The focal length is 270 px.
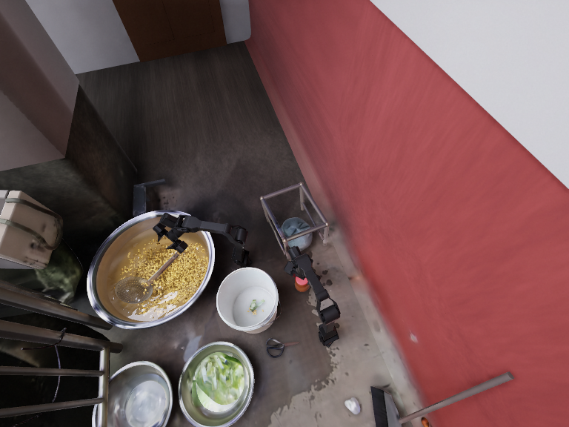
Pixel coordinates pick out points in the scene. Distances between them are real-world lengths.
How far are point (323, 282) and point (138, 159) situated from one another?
1.664 meters

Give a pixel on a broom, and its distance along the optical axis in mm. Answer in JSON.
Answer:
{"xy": [390, 417], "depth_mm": 1194}

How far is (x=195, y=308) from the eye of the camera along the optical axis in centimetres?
152.8

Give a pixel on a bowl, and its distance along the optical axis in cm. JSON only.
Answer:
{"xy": [233, 402], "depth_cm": 126.7}

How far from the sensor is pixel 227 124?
2.287 meters

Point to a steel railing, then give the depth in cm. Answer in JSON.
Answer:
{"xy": [104, 348], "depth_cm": 129.8}

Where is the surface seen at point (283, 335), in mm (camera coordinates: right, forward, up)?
(-6, 1439, -640)

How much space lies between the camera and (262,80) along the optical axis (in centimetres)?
257.5

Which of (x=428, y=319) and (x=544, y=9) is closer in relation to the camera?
(x=544, y=9)

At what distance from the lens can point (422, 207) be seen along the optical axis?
0.926 meters

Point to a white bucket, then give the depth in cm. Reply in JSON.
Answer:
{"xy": [238, 293], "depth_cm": 153.8}

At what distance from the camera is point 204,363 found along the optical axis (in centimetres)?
133.6

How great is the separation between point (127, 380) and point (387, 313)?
131.6cm

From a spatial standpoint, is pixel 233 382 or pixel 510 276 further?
pixel 233 382

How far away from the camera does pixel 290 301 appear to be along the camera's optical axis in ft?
5.012

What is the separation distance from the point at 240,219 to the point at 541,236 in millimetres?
1485

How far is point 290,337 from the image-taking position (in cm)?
143.3

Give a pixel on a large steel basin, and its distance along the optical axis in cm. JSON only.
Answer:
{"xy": [116, 236], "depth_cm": 155.5}

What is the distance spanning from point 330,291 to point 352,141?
82.4 centimetres

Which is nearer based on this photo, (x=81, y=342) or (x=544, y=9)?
(x=544, y=9)

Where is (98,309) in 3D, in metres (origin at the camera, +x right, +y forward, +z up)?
(-0.908, 1.336, -0.467)

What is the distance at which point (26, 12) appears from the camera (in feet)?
3.786
